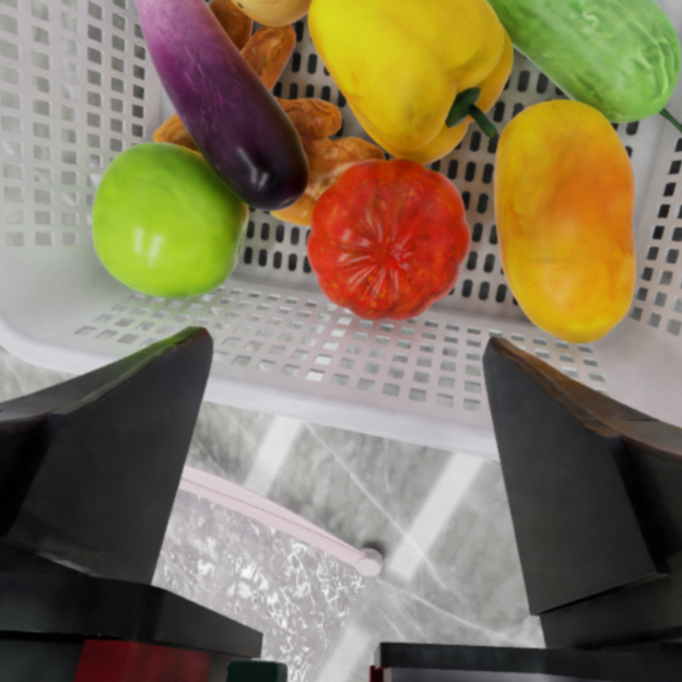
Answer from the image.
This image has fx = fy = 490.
Judging from the image, how far is the orange yellow mango located at (572, 174) from the yellow bell pepper located at (403, 86)? Reply in plain English. That's roughly 8.1 centimeters.
Judging from the image, how far is the surface at (670, 130) from the purple eggplant located at (247, 153)? Reply in plain English. That's roughly 20.4 centimeters.
Judging from the image, how far is the green apple located at (152, 193) from the red orange vegetable located at (384, 231)? Reply in plain English. That's roughly 10.9 centimeters.
